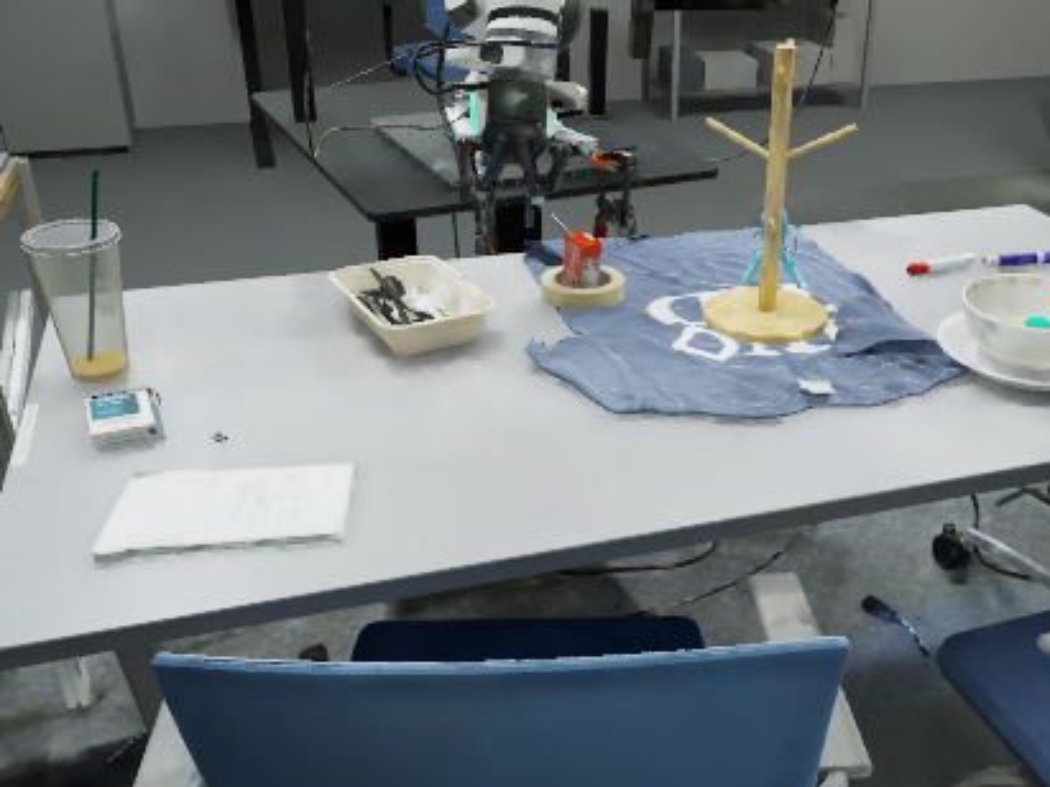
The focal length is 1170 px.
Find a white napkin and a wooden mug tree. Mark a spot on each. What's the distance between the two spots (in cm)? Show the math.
White napkin: at (157, 499), depth ≈ 110.4 cm
Wooden mug tree: at (795, 320), depth ≈ 149.8 cm
Difference across the image ≈ 68.3 cm
Depth difference = 149.8 − 110.4 = 39.4 cm
Total distance = √(difference across the image² + depth difference²) = √(68.3² + 39.4²) = 78.8 cm
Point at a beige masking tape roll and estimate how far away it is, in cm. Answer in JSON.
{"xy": [553, 292], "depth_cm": 154.3}
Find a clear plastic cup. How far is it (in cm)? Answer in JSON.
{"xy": [100, 333], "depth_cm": 129.9}
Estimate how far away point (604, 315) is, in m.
1.530
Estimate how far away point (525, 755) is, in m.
0.756
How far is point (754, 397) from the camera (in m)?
1.333
